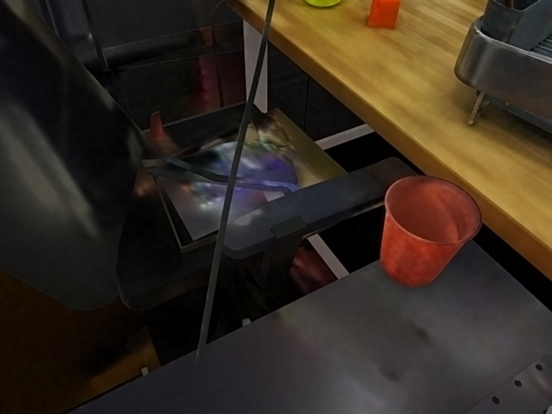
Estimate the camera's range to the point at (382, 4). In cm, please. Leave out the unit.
75.7
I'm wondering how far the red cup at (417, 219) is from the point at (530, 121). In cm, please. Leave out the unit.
25.0
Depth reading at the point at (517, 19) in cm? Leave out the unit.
47.0
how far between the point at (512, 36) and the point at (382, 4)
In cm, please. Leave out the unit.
33.0
